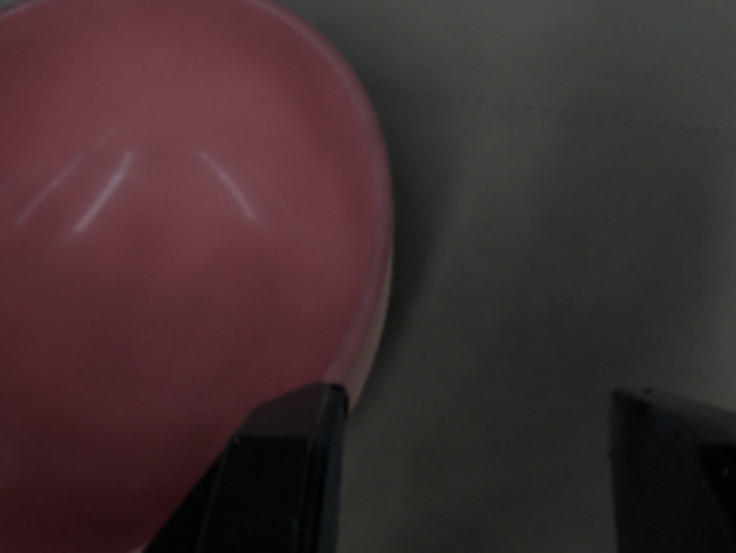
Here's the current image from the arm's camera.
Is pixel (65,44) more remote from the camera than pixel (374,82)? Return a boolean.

False

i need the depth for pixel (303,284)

~8.3 inches

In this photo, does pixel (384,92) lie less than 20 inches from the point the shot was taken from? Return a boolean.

True

